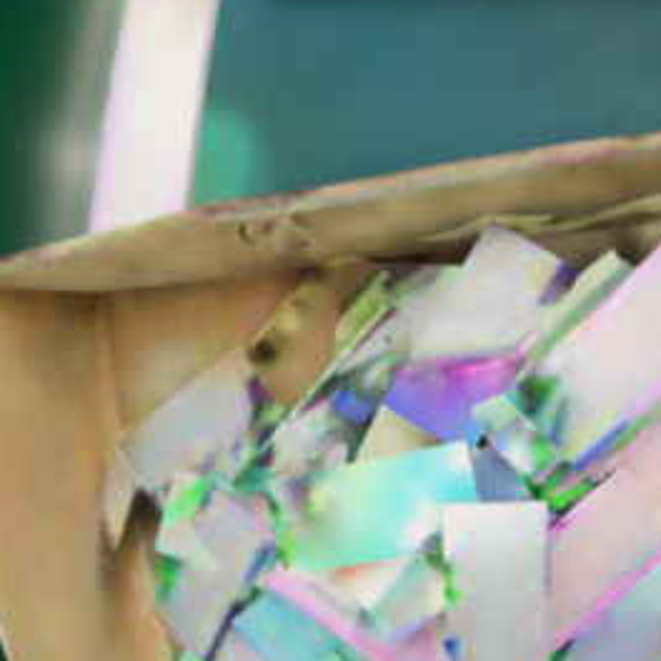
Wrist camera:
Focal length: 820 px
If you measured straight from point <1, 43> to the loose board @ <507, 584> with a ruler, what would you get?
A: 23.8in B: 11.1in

B: 11.1in

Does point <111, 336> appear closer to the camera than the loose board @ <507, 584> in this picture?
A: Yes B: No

B: No

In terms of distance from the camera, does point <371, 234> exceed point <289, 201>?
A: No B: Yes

B: Yes

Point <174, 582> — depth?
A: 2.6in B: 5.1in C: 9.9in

C: 9.9in

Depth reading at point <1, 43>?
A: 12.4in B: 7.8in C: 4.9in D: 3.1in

A: 12.4in

